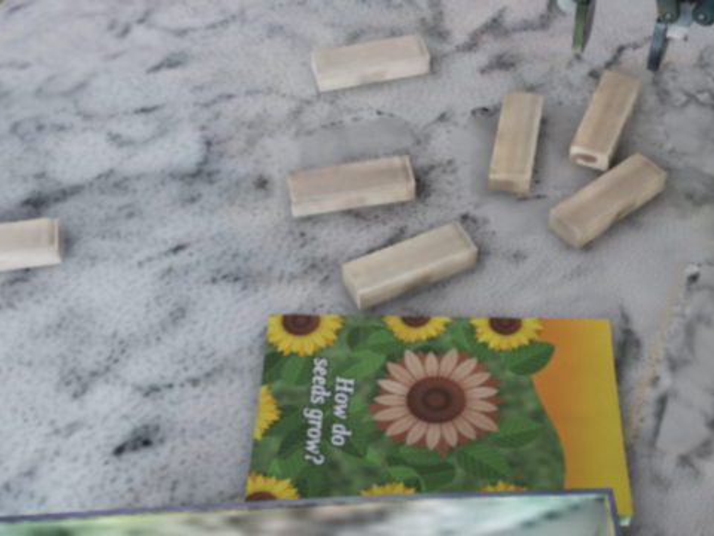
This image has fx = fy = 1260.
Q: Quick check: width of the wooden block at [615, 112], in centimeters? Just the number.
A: 2.6
